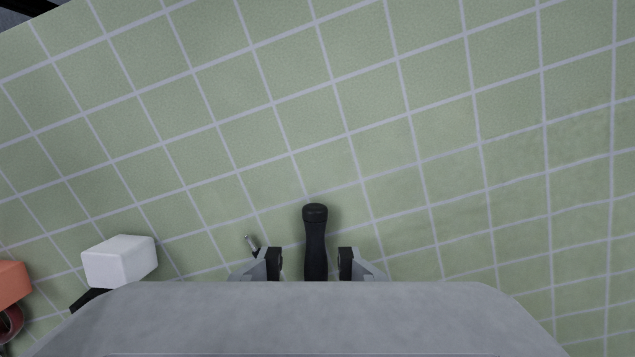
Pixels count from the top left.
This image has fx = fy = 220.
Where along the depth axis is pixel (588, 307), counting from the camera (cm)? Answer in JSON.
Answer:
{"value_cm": 21.1}
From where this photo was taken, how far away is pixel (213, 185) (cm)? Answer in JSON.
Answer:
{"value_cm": 18.3}
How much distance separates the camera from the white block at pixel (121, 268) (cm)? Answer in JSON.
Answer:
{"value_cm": 17.0}
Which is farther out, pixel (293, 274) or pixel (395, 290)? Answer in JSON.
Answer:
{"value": "pixel (293, 274)"}
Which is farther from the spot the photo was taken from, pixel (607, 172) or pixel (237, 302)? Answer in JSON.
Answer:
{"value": "pixel (607, 172)"}
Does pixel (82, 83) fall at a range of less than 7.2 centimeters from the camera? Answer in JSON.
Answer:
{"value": false}
